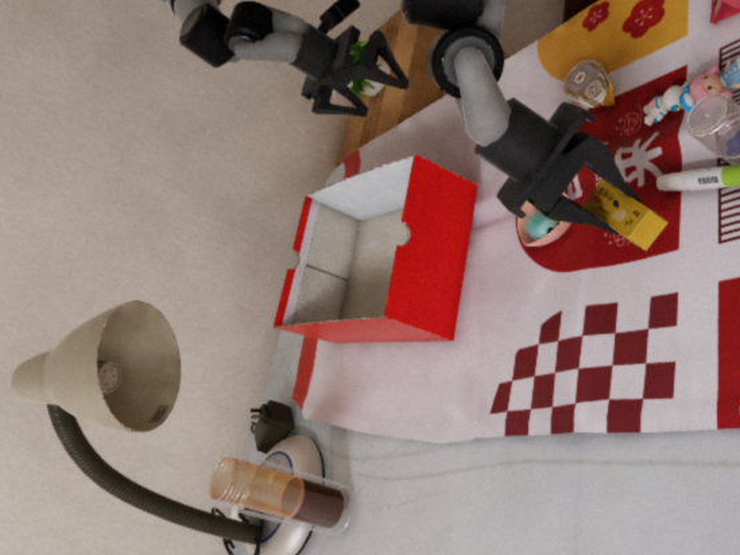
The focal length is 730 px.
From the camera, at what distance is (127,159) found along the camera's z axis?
1.192 metres

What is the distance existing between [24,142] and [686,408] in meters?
0.983

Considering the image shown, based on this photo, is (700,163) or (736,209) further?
(700,163)

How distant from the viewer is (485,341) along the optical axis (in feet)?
2.624

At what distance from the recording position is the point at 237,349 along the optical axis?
4.059 ft

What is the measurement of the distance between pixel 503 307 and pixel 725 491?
311 mm

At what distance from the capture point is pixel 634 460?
60.2 centimetres

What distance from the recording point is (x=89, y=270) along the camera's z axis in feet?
3.666

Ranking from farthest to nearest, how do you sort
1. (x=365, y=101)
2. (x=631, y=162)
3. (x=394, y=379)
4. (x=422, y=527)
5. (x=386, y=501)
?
(x=365, y=101), (x=394, y=379), (x=386, y=501), (x=422, y=527), (x=631, y=162)

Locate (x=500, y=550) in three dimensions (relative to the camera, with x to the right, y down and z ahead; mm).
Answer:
(121, 251, 678)

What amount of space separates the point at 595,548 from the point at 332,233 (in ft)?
1.977

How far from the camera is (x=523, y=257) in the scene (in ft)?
2.615

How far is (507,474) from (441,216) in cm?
30.6

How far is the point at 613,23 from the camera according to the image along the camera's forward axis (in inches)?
32.69

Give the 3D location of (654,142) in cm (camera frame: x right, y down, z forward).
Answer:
(27.8, -13.2, 69.8)

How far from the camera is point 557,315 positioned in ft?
2.357

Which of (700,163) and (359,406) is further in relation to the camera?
(359,406)
